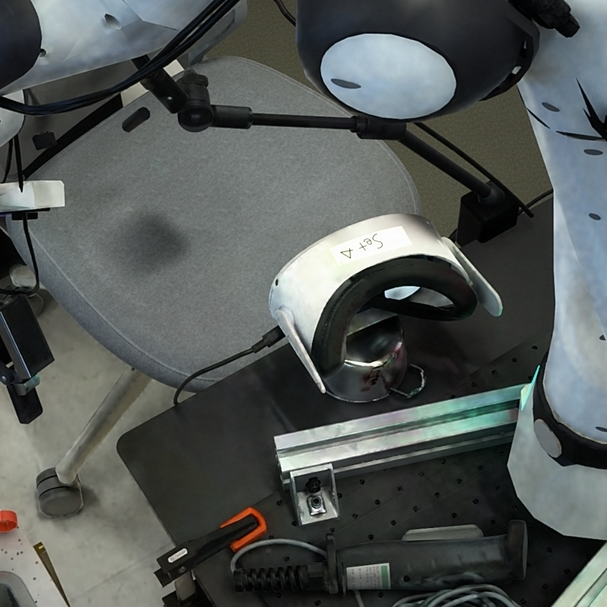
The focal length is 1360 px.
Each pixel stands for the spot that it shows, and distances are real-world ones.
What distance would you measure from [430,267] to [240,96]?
70.0cm

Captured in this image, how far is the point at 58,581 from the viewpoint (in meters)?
1.476

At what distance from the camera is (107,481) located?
2.065 metres

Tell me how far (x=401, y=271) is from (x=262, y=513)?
0.846ft

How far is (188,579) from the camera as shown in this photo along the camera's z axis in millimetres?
1240

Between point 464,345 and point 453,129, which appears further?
point 453,129

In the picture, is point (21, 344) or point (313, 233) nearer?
point (21, 344)

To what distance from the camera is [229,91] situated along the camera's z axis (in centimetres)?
186.6

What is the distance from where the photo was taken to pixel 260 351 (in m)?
1.655

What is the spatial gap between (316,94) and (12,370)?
92.1 cm

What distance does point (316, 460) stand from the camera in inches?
48.73

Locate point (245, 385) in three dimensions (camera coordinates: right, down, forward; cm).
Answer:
(-5.8, 8.1, 134.5)

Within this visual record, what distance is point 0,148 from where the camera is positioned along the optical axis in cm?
168.4

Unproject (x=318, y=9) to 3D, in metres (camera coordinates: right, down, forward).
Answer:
(0.007, -0.142, 0.658)

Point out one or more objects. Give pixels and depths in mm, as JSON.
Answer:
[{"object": "headset", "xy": [326, 309], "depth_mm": 1208}, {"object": "shiny metal container", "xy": [379, 347], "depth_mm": 1299}, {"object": "coiled grey cable", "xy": [433, 601], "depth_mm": 1170}]

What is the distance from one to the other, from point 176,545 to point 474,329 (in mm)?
372

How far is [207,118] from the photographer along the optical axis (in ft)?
3.886

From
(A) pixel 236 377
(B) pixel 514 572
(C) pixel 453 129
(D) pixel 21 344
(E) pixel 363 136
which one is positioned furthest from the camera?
(C) pixel 453 129
